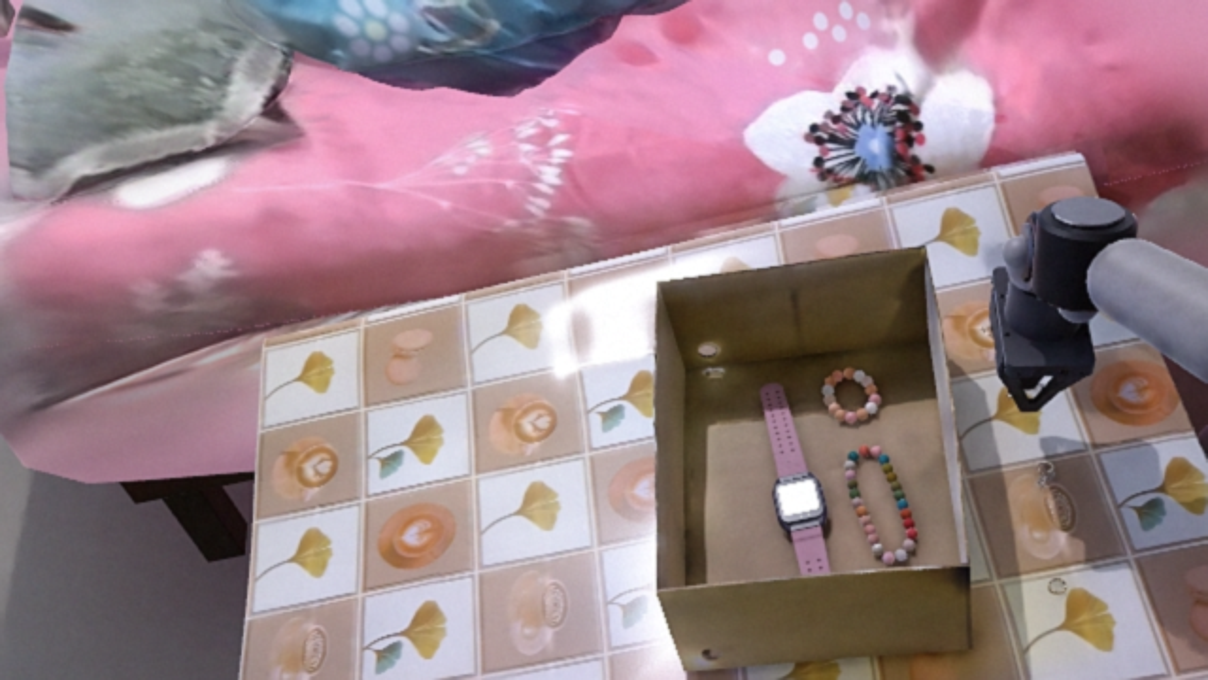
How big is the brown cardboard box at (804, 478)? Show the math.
True size ≈ 33.2 cm
Opposite edges: (785, 264), (821, 660)
Size in the image = sqrt((821 - 785)^2 + (660 - 264)^2) = 398 px
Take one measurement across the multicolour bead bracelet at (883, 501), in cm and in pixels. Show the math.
True size ≈ 4.1 cm
Opposite edges: (856, 513), (903, 494)
Size in the image = sqrt((903 - 856)^2 + (513 - 494)^2) = 51 px
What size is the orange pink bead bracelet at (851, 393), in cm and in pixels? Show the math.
True size ≈ 4.4 cm
Opposite edges: (827, 406), (872, 383)
Size in the image = sqrt((872 - 827)^2 + (406 - 383)^2) = 51 px
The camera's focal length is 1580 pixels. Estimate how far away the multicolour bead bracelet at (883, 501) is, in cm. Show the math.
Depth = focal length * true size / size in the image = 1580 * 4.1 / 51 = 127.0 cm
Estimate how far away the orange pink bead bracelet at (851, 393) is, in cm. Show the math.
Depth = focal length * true size / size in the image = 1580 * 4.4 / 51 = 136.3 cm
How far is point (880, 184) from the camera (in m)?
1.496
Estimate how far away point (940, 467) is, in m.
1.293
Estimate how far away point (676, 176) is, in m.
1.544
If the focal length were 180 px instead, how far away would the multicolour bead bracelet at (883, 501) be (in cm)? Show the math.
Depth = focal length * true size / size in the image = 180 * 4.1 / 51 = 14.5 cm
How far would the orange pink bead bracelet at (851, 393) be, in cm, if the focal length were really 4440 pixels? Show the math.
Depth = focal length * true size / size in the image = 4440 * 4.4 / 51 = 383.1 cm
